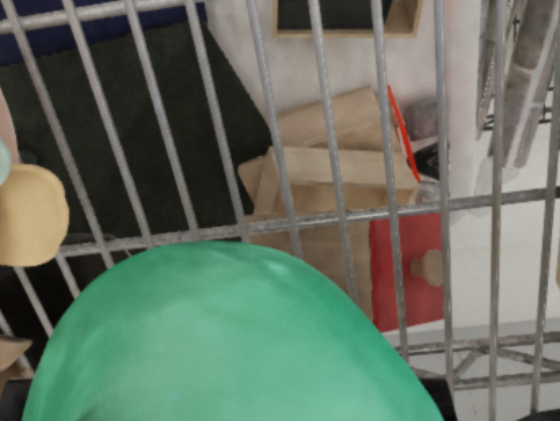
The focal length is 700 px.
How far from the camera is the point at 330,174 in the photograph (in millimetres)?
608

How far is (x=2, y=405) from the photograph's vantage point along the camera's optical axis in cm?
10.5

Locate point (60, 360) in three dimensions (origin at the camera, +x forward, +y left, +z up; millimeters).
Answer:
(98, 30, -20)

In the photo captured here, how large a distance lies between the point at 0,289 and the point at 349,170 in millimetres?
307

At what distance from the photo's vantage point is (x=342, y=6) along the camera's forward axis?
0.603 metres

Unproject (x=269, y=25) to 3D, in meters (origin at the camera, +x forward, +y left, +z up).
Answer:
(0.675, 0.011, 0.184)

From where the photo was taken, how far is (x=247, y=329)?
0.093 meters

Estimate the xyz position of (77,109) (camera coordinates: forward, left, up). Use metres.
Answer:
(0.648, 0.193, 0.097)

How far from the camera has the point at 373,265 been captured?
0.507 m

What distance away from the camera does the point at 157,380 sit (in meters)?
0.088

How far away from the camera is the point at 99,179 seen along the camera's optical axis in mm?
701

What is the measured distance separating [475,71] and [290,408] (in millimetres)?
657

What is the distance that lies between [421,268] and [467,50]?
254mm

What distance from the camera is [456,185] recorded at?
78.8cm

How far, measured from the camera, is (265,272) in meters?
0.101

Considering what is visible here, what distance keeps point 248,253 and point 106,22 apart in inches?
21.50
